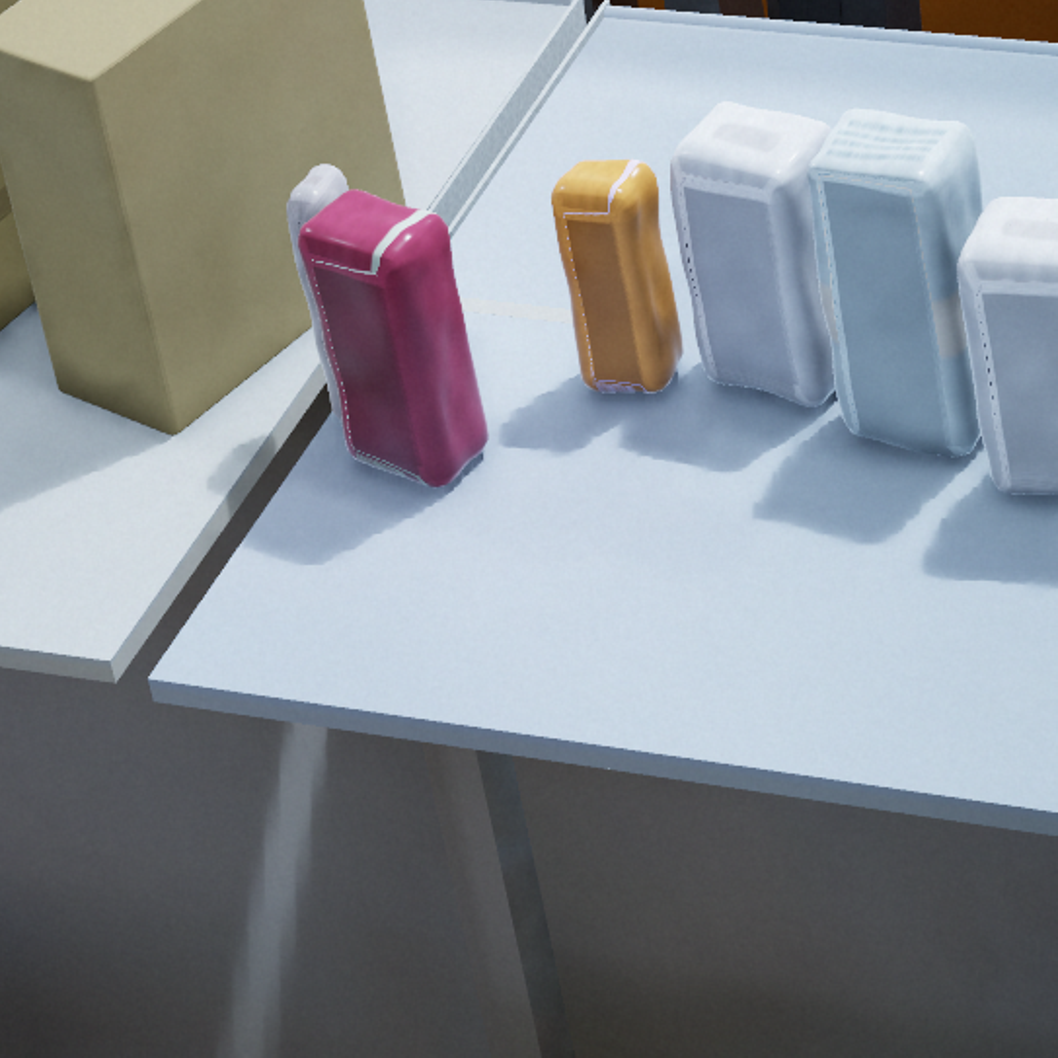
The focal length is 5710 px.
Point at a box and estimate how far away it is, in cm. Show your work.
Position in the image: (421, 394)
Endpoints: (361, 191), (433, 487)
Span in pixels = sqrt((433 - 361)^2 + (487 - 191)^2) = 305 px
Physical span ≈ 15.9 cm
Distance = focal length * physical span / span in pixels = 5710 * 15.9 / 305 = 297.7 cm
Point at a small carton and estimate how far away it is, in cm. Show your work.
Position in the image: (147, 209)
Endpoints: (8, 194), (383, 98)
Span in pixels = sqrt((383 - 8)^2 + (194 - 98)^2) = 387 px
Physical span ≈ 21.8 cm
Distance = focal length * physical span / span in pixels = 5710 * 21.8 / 387 = 321.6 cm
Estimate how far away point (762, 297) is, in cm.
291.8
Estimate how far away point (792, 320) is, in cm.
291.5
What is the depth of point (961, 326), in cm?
285.3
